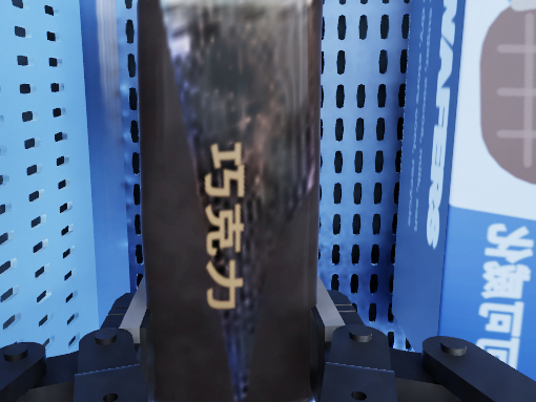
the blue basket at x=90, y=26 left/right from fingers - Left 49 millimeters.
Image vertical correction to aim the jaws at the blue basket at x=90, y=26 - Up.
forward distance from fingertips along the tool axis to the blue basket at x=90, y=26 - 32 millimeters.
